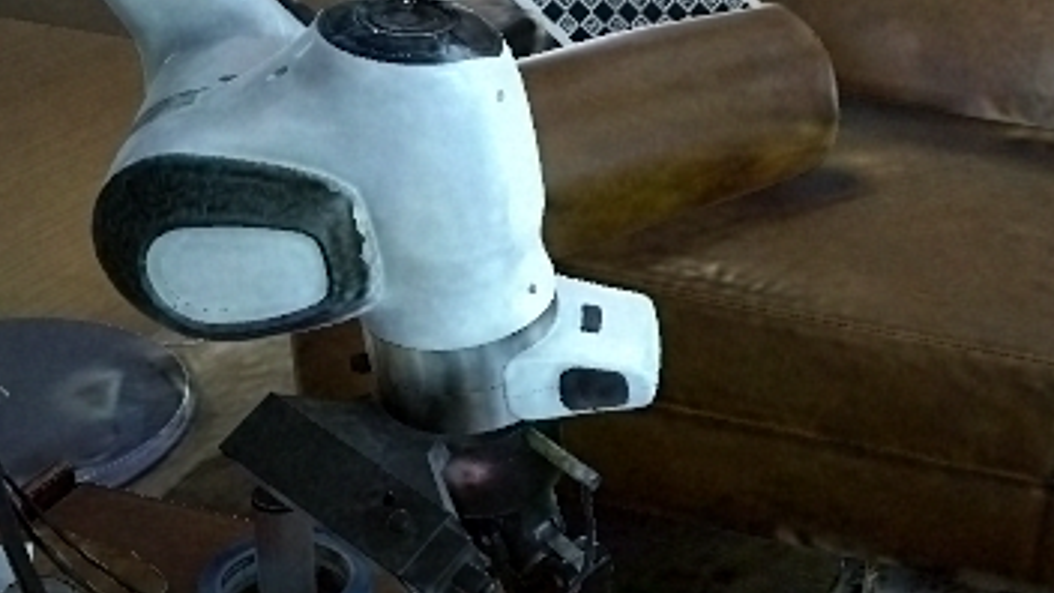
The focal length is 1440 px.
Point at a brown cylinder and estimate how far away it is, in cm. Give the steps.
Pixel: (648, 139)
Edges: (650, 23), (702, 209)
Apparent size = √((702 − 650)² + (209 − 23)²) = 193 px
True size ≈ 17.7 cm
Distance = focal length × true size / apparent size = 1440 × 17.7 / 193 = 132.1 cm
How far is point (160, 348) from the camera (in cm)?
189.4
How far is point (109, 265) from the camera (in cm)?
56.9
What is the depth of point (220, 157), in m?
0.55
